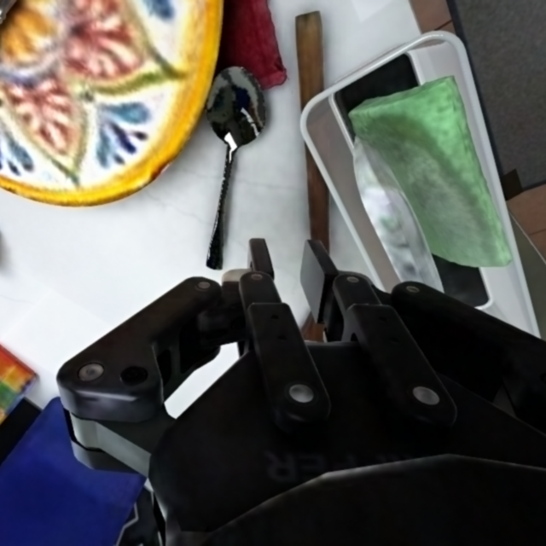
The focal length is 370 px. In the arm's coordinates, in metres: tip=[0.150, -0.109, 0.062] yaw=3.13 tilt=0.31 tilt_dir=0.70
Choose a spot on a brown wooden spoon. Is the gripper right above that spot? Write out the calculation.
Brown wooden spoon: at (309, 54)
Where the gripper would land: (300, 162)
Error right in the picture ≈ -0.005 m (as if seen from straight overhead; perspective puts the point's pixel right of the landing spot)
Error up in the picture ≈ 0.068 m
Picture right, in the arm's axes = (cos(yaw), sin(yaw)) = (cos(3.13), sin(3.13)) = (-1.000, 0.012)
Picture up, in the arm's axes = (-sin(yaw), cos(yaw)) = (-0.012, -1.000)
Move = error right * picture right + error up * picture up = -0.005 * (-1.000, 0.012) + 0.068 * (-0.012, -1.000) = (0.004, -0.068) m
New position = tip + move = (0.150, -0.109) + (0.004, -0.068) = (0.154, -0.177) m
Length of the move = sqrt(0.004^2 + (-0.068)^2) = 0.068 m
Lined up (within 0.02 m)? 0.068 >= 0.02, so no
